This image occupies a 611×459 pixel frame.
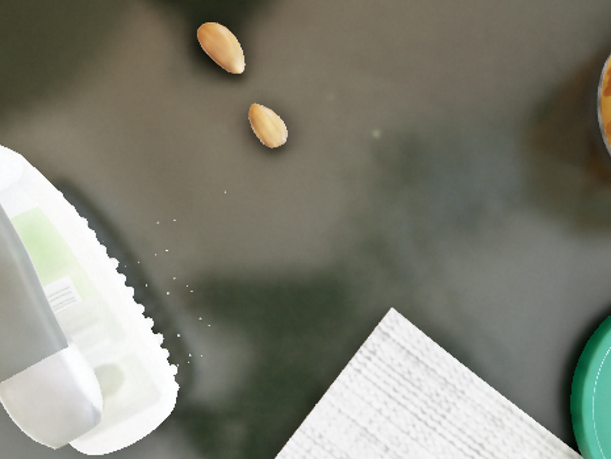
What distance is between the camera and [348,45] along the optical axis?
193mm

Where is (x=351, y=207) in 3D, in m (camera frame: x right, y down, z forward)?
(0.017, -0.008, 0.186)

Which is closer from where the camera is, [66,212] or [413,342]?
[66,212]

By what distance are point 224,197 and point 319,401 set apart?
8.4cm

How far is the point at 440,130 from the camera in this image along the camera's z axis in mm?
191

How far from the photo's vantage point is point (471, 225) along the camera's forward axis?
18.8 centimetres

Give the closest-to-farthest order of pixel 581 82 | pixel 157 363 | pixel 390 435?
pixel 157 363, pixel 390 435, pixel 581 82

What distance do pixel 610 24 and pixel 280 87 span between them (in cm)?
13.0

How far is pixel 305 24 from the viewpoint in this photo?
0.193 meters

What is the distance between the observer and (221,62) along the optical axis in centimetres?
18.3

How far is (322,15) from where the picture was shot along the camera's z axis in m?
0.194

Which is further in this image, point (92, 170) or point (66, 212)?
point (92, 170)

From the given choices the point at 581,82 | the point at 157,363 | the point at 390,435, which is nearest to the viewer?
the point at 157,363

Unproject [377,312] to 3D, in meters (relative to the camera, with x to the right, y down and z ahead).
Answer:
(0.027, 0.031, 0.182)

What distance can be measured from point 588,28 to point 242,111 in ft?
0.451

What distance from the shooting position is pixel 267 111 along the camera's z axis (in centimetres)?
18.2

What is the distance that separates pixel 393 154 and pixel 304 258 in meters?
0.052

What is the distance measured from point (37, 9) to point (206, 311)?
0.134 m

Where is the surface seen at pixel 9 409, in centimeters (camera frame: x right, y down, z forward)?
(-7.2, 4.4, 11.1)

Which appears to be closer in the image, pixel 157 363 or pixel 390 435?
pixel 157 363

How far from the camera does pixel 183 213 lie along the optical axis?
0.596 ft

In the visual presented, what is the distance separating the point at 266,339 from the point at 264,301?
14 millimetres

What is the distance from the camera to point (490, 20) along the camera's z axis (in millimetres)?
197
